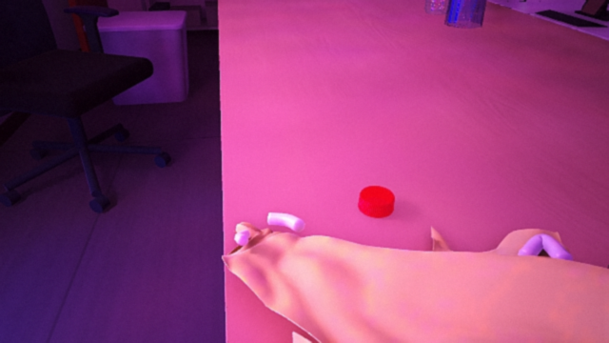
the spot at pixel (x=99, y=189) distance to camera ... 156 centimeters
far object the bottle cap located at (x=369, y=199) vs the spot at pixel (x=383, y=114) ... The spot at pixel (x=383, y=114)
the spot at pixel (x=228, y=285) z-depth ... 29 centimeters
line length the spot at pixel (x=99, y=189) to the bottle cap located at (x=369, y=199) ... 147 centimeters
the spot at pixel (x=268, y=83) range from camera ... 63 centimeters
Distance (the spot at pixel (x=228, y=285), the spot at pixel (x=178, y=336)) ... 96 centimeters
